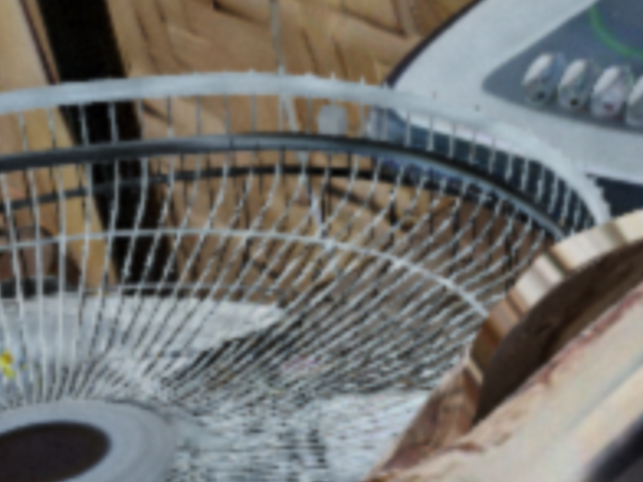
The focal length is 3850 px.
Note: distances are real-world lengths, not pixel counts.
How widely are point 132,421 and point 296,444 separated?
71 mm

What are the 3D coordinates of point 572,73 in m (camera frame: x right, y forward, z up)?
(0.120, 1.837, 0.080)

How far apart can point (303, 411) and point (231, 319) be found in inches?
5.53

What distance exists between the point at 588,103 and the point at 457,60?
88 mm

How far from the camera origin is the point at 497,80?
1.872m

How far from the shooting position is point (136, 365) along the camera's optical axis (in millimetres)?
1666

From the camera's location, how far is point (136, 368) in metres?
1.706

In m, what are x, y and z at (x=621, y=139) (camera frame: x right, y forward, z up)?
(0.142, 1.818, 0.048)

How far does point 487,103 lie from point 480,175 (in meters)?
0.199

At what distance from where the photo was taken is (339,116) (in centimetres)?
173.0

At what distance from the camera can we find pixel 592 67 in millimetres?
1842

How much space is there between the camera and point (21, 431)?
159.8 centimetres

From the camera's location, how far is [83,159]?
69.85 inches

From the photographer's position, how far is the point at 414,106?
1701mm

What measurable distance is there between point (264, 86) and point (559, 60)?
17.7 cm

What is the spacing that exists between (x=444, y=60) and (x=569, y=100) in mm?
96

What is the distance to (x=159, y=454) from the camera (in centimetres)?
156.3

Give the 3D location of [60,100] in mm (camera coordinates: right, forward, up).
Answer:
(-120, 1773, 65)
